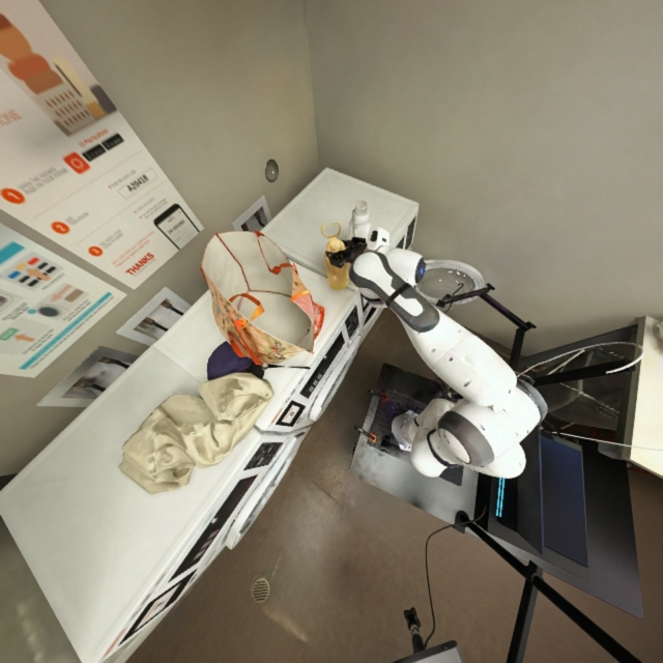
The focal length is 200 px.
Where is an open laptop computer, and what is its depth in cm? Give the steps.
Pixel: (559, 497)
Opposite edges: (498, 500), (584, 494)
Apparent size = √((584 - 498)² + (500 - 494)²) = 86 px
Real size ≈ 33.9 cm
Depth = focal length · real size / apparent size = 200 · 33.9 / 86 = 78.8 cm
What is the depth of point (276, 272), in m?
0.666
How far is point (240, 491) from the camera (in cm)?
78.4
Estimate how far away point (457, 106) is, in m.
0.876
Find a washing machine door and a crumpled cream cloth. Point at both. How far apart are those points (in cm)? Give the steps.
Washing machine door: pixel (320, 399), depth ≈ 110.3 cm
Crumpled cream cloth: pixel (149, 460), depth ≈ 54.9 cm
Offset across the image ≈ 43.9 cm
Depth offset = 110.3 - 54.9 = 55.4 cm
Total distance = √(offset across the image² + depth offset²) = √(43.9² + 55.4²) = 70.7 cm
